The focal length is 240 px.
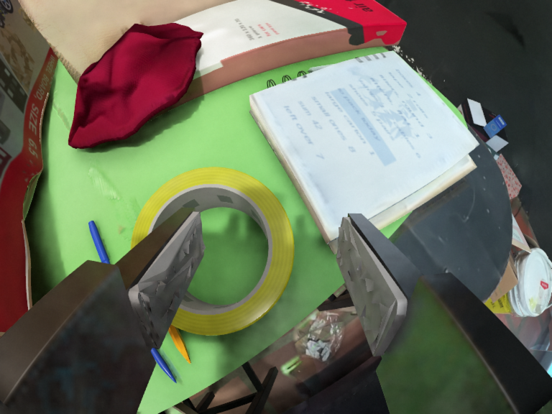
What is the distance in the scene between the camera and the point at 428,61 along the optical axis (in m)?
1.112

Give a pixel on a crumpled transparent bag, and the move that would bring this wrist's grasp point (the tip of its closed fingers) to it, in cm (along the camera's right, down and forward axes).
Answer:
(313, 348), offset (13.7, 50.6, 70.6)

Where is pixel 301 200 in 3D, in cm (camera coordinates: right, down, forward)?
(2.1, -0.5, 19.8)

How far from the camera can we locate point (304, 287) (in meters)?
0.177

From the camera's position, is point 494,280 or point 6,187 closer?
point 6,187

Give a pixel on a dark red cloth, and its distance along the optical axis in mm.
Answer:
[149,67], 167 mm

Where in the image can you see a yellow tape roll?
(216, 190)

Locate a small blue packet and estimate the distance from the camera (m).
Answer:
(497, 121), 0.762 m

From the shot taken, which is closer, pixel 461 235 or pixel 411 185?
pixel 411 185

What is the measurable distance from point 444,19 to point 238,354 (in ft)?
5.321

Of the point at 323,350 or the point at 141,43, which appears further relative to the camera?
the point at 323,350

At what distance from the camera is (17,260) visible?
0.118 meters

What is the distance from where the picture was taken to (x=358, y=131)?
197 mm

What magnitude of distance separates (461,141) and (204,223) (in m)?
0.264

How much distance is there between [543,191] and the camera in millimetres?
782

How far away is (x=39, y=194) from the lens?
19.9 centimetres

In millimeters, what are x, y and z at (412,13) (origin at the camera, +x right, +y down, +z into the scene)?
(801, -1133, 941)

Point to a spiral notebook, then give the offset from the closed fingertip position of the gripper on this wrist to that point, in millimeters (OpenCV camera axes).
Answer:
(343, 118), offset (61, -87, 129)

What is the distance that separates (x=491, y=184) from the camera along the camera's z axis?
25.1cm

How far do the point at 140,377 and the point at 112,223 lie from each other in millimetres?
203

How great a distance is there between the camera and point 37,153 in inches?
7.53

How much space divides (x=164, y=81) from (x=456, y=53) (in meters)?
1.544
